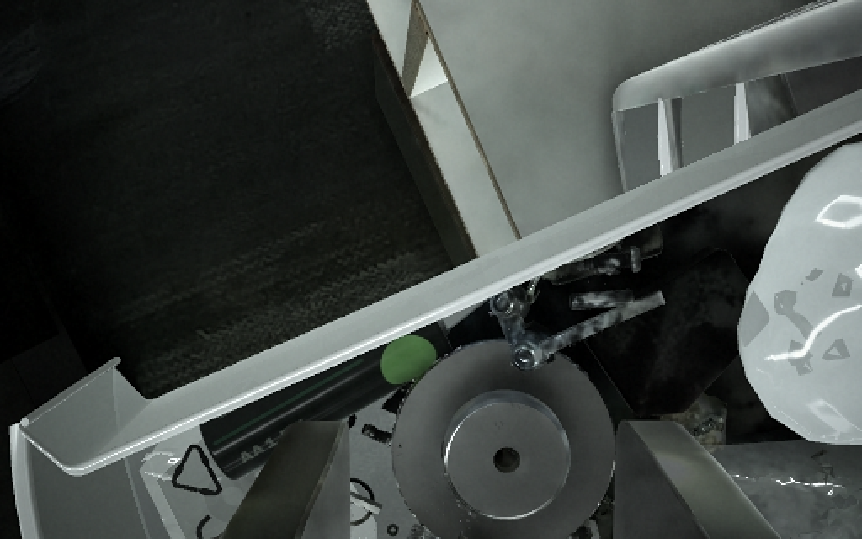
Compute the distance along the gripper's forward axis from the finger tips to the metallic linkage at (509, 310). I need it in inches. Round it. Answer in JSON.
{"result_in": 3}

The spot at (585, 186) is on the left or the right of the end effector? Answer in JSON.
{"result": "right"}

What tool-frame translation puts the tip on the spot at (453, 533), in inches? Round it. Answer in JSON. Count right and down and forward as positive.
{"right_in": 0, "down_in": 1, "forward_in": 3}

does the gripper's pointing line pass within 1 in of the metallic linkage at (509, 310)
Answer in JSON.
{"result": true}

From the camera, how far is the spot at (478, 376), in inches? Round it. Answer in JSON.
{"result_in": 7}

